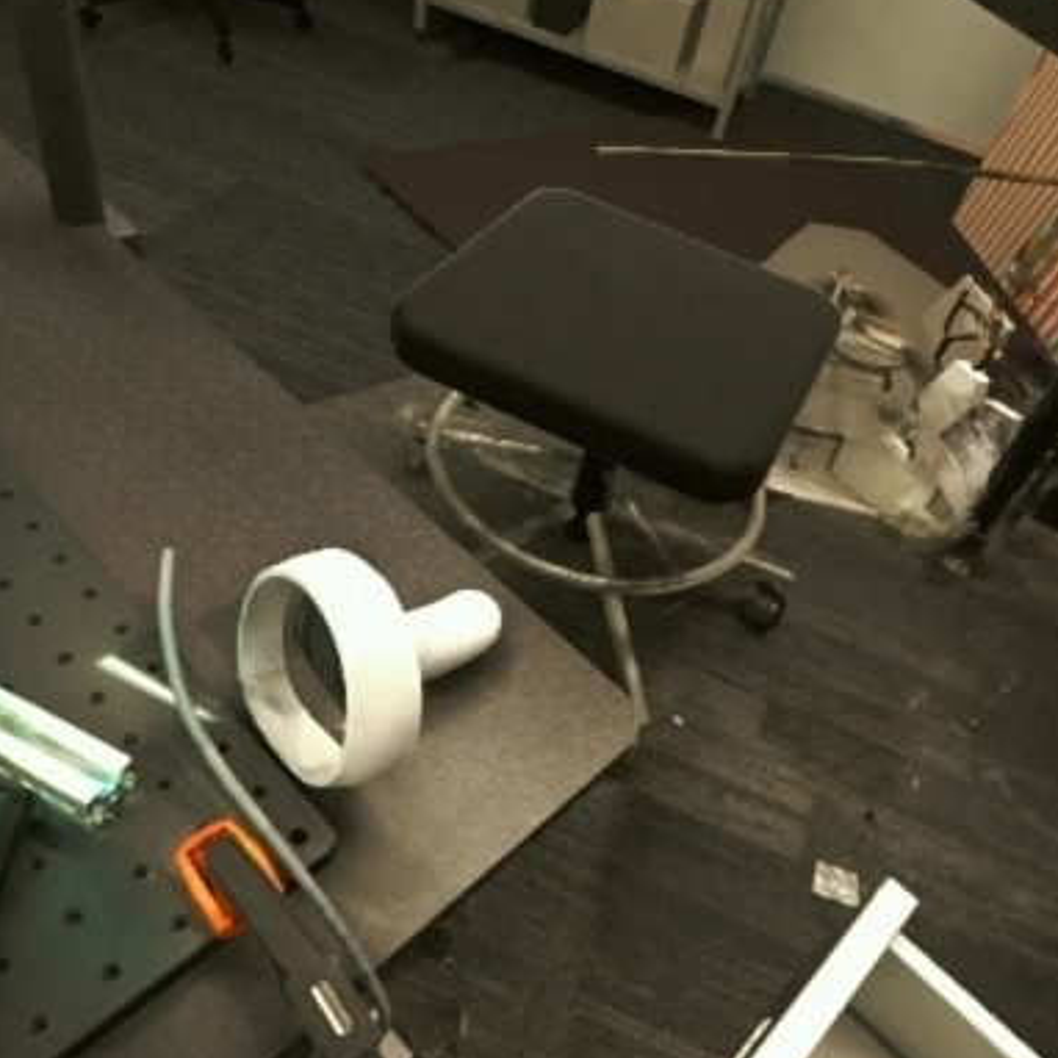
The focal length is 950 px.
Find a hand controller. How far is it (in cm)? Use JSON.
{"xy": [366, 674], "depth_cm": 34.0}
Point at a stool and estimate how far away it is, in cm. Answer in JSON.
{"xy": [522, 322], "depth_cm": 107.0}
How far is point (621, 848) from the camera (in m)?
1.24
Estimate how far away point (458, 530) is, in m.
1.57
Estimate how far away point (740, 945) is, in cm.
118.6
